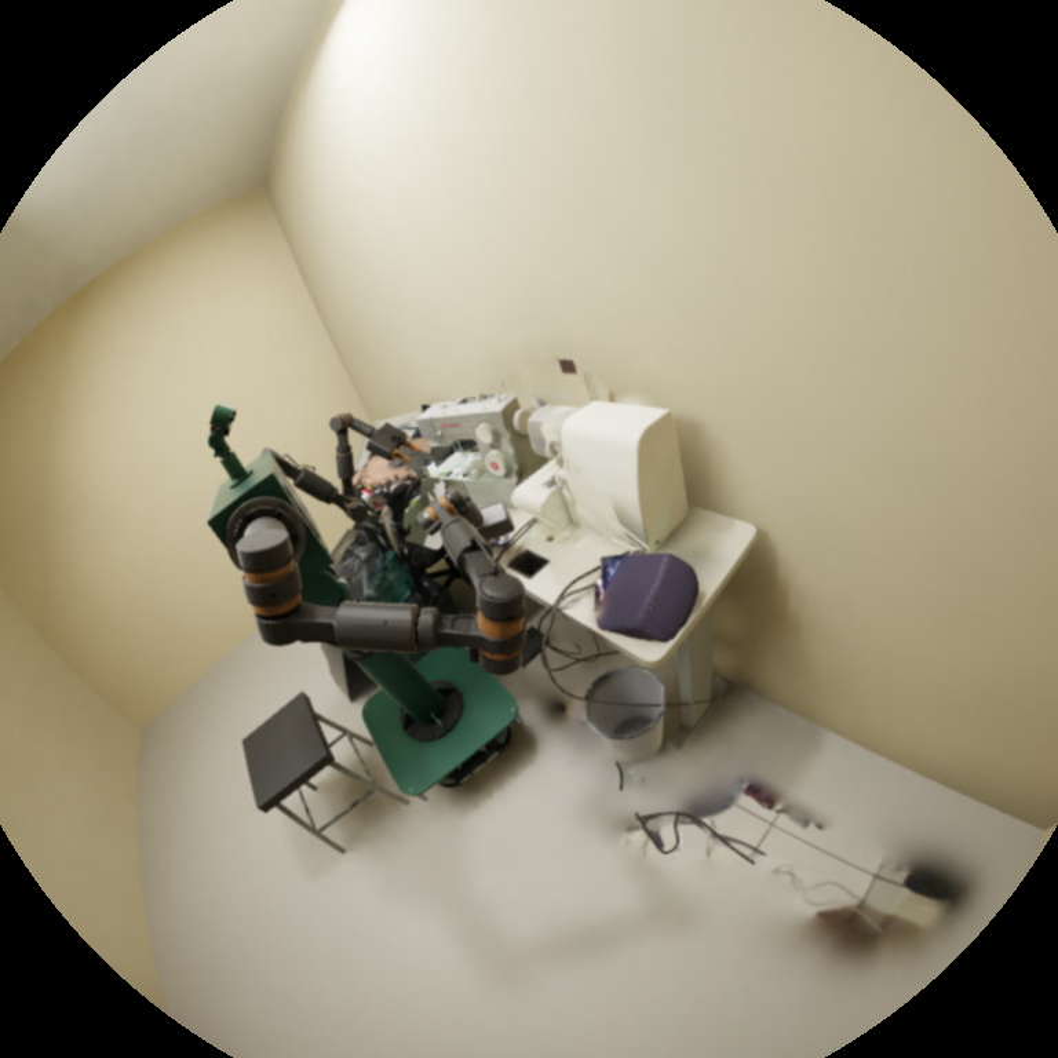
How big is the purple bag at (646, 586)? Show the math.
Physical size ≈ 16.5 cm
Opposite edges: (636, 639), (653, 553)
Size in the image = sqrt((653 - 636)^2 + (639 - 553)^2) = 88 px
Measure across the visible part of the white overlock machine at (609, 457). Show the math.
Physical size ≈ 30.3 cm
Opposite edges: (593, 530), (621, 403)
Size in the image = sqrt((621 - 593)^2 + (530 - 403)^2) = 130 px
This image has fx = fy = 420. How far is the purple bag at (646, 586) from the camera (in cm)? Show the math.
Distance = focal length * physical size / size in the image = 420 * 16.5 / 88 = 78.8 cm
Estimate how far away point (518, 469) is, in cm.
113.7
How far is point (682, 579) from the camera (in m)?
0.73
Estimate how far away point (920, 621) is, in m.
0.59
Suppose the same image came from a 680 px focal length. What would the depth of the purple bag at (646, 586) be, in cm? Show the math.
Distance = focal length * physical size / size in the image = 680 * 16.5 / 88 = 127.5 cm
